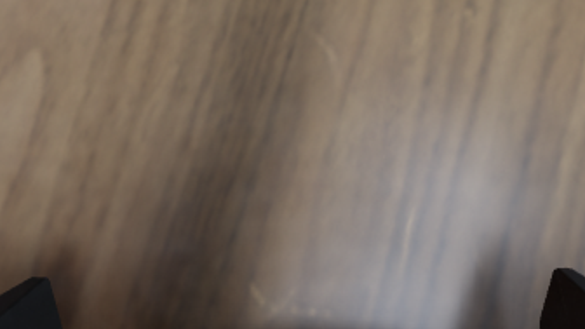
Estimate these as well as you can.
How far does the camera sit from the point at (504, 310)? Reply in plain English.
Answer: The photo places the point at (504, 310) at a depth of 13.5 cm.
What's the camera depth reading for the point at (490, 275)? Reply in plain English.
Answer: In this image, the depth of the point at (490, 275) is roughly 13.6 cm.
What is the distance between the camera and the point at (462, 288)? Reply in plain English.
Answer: The depth of the point at (462, 288) is 13.6 cm.
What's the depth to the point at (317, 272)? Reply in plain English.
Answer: The estimated depth of the point at (317, 272) from the camera is 13.8 cm.
